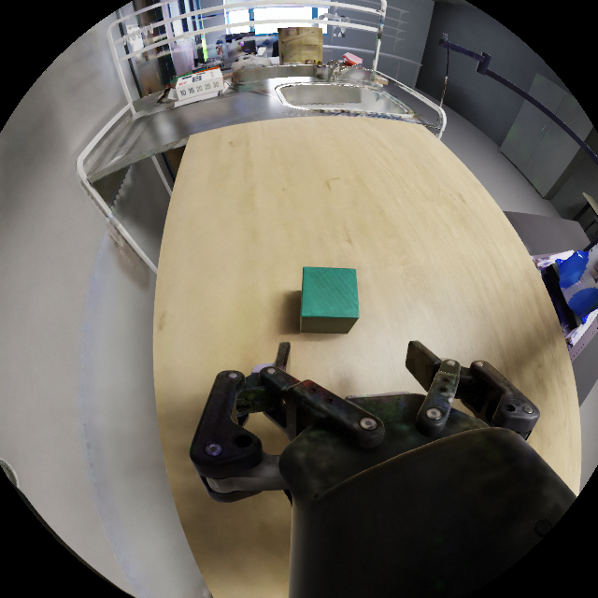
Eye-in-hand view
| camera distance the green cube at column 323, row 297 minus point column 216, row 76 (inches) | -13.1 |
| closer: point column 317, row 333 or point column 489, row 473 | point column 489, row 473 |
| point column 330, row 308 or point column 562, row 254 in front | point column 330, row 308 |
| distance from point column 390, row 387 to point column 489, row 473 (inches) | 8.4 |
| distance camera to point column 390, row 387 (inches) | 8.6 |
